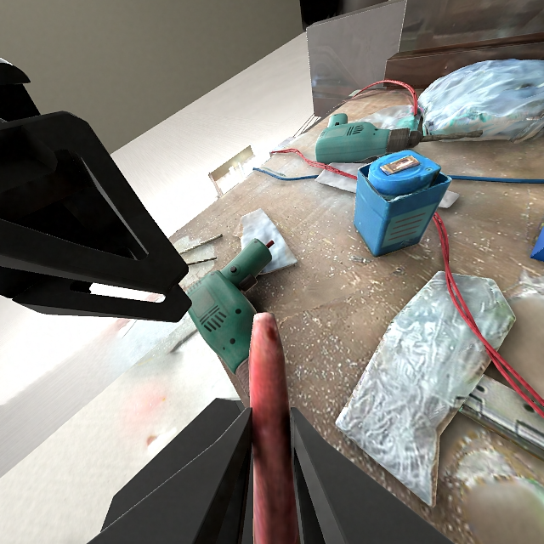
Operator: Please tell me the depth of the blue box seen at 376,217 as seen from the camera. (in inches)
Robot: 8.4 inches
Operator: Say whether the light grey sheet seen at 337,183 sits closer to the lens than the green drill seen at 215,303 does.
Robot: No
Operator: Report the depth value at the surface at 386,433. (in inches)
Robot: 6.0 inches
